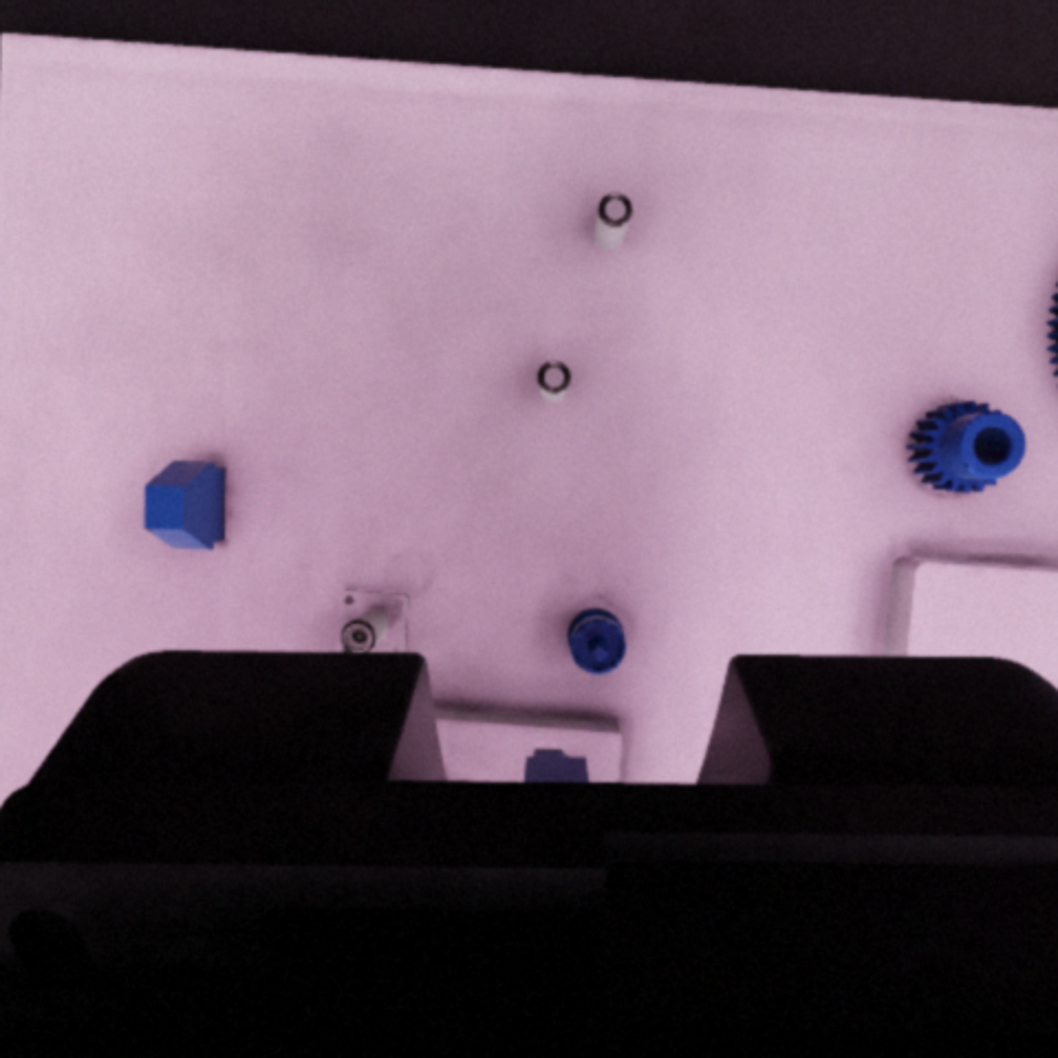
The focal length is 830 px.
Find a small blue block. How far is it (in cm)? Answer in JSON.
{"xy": [195, 521], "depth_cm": 19.1}
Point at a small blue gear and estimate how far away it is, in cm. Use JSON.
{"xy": [953, 430], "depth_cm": 19.3}
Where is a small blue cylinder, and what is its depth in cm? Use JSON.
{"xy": [585, 640], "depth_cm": 19.9}
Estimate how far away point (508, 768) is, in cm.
20.6
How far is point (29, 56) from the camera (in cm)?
20.6
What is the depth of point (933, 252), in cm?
20.6
